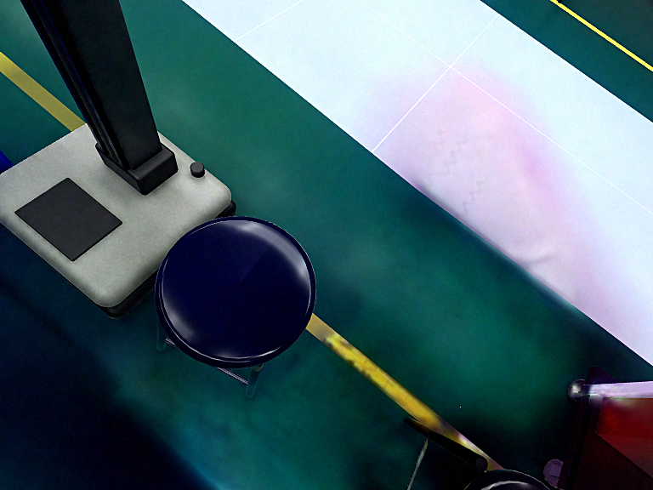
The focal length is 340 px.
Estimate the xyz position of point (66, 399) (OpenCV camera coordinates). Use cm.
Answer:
(-68.2, 40.5, 90.4)

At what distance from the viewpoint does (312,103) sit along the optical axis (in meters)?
1.514

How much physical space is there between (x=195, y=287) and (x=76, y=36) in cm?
46.3

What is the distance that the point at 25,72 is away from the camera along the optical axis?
1.241m

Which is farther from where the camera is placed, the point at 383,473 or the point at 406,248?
the point at 406,248

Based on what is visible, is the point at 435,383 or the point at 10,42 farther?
the point at 10,42

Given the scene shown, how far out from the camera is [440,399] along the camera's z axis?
113.7 cm

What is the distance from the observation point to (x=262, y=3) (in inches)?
66.58

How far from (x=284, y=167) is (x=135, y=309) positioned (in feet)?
2.349

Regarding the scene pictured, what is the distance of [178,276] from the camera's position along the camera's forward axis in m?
0.658

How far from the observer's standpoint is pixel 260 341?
64.8 cm

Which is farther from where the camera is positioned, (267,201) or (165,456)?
(267,201)

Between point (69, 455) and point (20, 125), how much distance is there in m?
1.052

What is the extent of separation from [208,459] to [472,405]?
83.8 cm

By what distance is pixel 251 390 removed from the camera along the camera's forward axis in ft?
2.908

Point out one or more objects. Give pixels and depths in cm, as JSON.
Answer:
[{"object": "stool", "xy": [247, 275], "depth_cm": 68.8}]

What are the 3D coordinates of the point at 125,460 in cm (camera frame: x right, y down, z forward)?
(-51.6, 55.3, 88.4)

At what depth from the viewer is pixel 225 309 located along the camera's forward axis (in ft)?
2.140
